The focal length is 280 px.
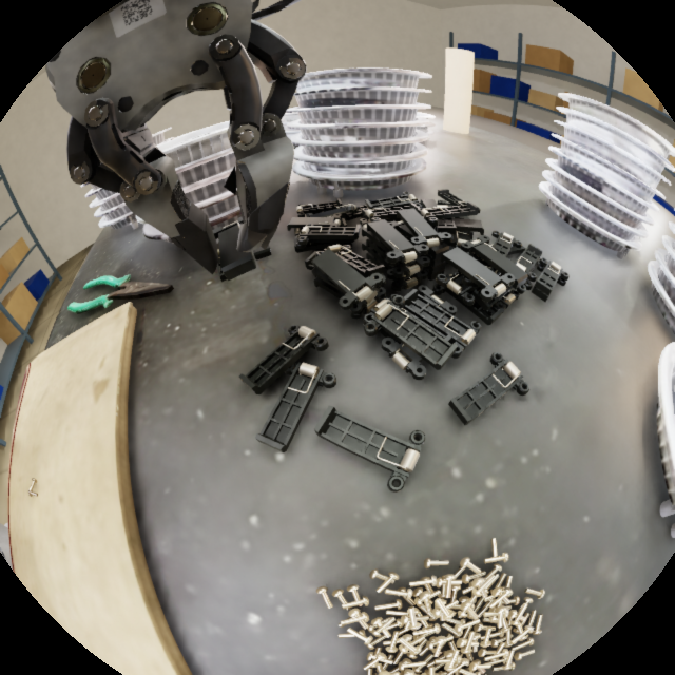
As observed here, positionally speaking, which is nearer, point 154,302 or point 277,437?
point 277,437

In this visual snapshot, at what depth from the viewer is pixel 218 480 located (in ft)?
0.374

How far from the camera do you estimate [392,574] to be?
7.9 cm

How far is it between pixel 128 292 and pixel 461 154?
621mm

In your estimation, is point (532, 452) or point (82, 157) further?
point (532, 452)

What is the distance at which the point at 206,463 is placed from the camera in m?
0.120

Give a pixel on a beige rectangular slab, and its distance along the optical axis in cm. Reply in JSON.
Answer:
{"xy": [76, 462], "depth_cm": 10.1}

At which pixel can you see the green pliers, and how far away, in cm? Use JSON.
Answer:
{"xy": [143, 291], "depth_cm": 20.6}

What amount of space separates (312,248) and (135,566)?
0.250 meters

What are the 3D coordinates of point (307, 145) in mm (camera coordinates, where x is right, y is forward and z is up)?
(-32, 243, 205)

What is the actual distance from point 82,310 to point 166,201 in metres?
0.237

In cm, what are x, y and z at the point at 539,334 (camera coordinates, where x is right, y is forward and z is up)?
(13.8, 15.4, 0.2)

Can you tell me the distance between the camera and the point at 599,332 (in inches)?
5.86

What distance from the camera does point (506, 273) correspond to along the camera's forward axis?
0.147 m

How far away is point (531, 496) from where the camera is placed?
0.095 meters

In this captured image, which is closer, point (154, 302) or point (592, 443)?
point (592, 443)

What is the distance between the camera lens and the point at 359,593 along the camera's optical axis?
79 mm

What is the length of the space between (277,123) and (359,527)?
0.164m

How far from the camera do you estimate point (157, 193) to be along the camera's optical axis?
8.0cm
